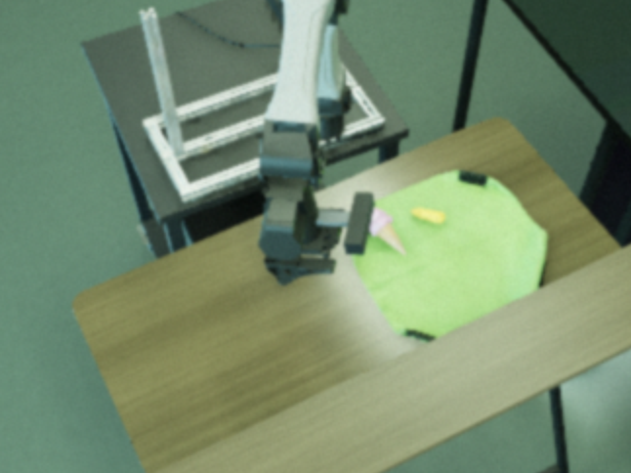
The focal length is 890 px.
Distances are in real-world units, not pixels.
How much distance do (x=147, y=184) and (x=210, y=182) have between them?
116 mm

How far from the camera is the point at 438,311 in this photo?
1.319m

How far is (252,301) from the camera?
1.336 m

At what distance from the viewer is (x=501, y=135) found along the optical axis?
5.005ft

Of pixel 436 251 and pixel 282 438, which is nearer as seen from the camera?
pixel 282 438

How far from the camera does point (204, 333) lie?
130.5cm

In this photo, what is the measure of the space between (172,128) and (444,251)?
49.3 centimetres

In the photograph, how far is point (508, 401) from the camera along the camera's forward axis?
1.096 m

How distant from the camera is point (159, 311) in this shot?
1329 millimetres

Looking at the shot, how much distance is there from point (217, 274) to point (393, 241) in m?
0.276

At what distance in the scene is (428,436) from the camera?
1.070 meters

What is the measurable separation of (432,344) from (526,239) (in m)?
0.330

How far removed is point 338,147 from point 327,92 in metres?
0.167

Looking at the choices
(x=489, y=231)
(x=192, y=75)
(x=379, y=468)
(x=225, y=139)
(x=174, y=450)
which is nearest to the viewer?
(x=379, y=468)

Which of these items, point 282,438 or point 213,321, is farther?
point 213,321

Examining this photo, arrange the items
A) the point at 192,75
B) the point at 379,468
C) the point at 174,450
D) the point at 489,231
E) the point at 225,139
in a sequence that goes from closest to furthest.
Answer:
the point at 379,468 < the point at 174,450 < the point at 489,231 < the point at 225,139 < the point at 192,75

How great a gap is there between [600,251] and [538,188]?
0.485ft

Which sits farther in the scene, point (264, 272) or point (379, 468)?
point (264, 272)

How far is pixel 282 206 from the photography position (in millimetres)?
1134

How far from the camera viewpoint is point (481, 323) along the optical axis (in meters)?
1.163

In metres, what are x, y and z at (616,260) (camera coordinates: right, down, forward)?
(0.409, 0.034, 1.219)

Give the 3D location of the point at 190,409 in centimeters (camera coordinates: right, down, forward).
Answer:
(-17.6, 24.3, 123.2)

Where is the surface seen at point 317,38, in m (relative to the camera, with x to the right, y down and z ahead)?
(0.002, -0.248, 1.137)
